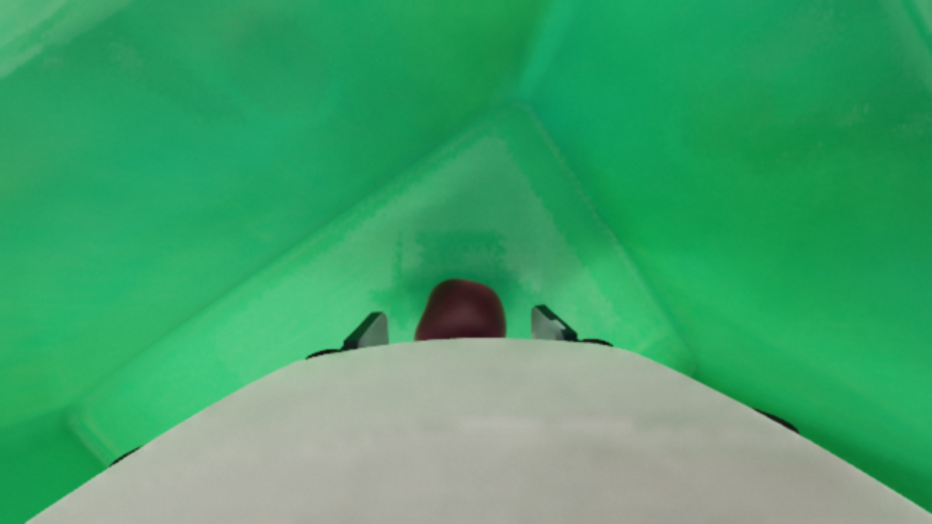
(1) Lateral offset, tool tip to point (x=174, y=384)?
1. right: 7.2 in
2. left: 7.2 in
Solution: 2.
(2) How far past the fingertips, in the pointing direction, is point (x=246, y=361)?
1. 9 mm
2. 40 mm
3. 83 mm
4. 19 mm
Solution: 4.
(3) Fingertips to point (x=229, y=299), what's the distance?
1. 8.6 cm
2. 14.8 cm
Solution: 2.
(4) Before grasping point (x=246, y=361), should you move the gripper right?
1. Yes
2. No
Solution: 2.
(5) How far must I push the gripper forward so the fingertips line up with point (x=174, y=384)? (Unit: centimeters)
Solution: 1.6 cm
